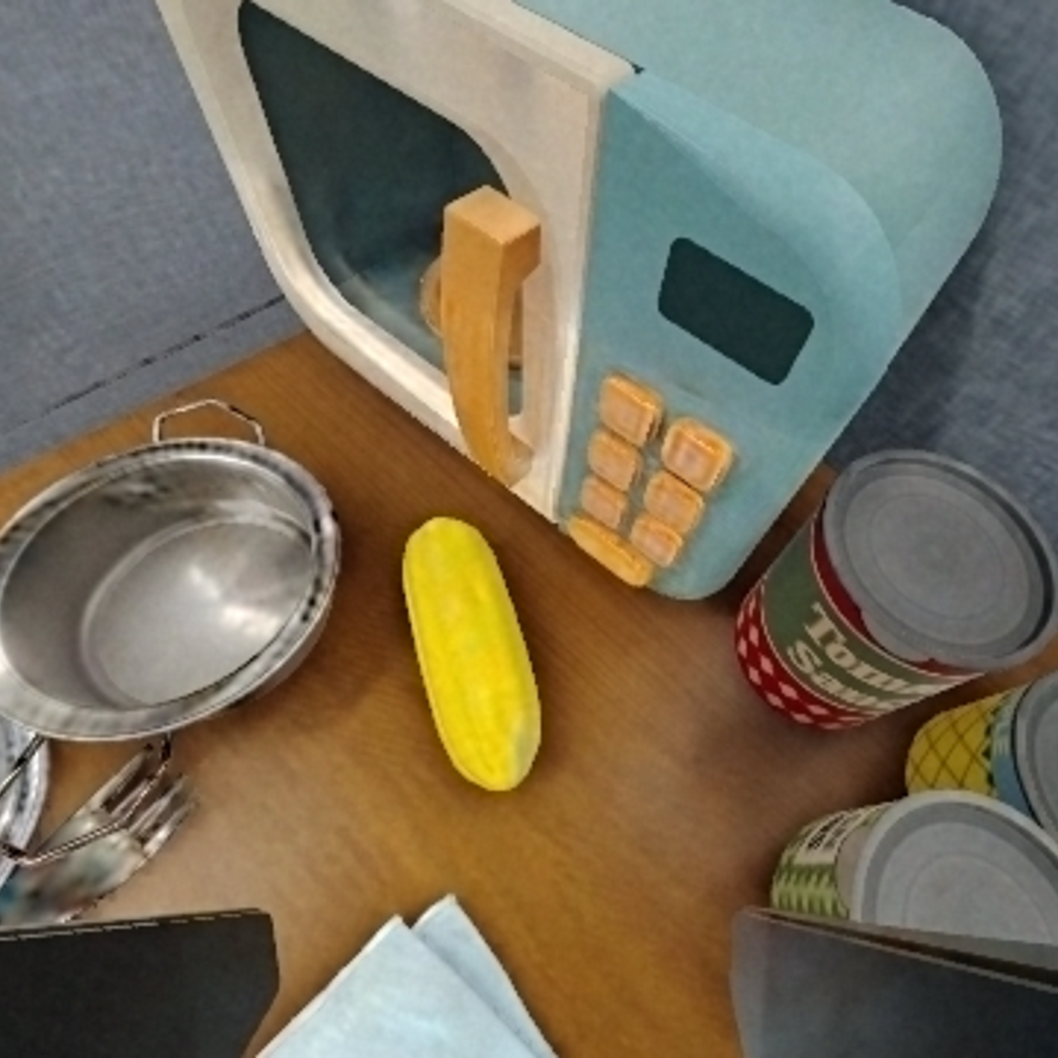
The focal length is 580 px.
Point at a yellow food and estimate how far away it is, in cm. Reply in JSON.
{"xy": [454, 556], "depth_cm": 18.6}
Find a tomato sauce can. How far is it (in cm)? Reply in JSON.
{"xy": [930, 574], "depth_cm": 14.8}
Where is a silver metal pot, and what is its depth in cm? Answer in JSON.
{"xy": [210, 530], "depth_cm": 20.7}
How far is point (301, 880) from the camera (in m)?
0.162
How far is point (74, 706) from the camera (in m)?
0.148
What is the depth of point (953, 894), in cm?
13.5
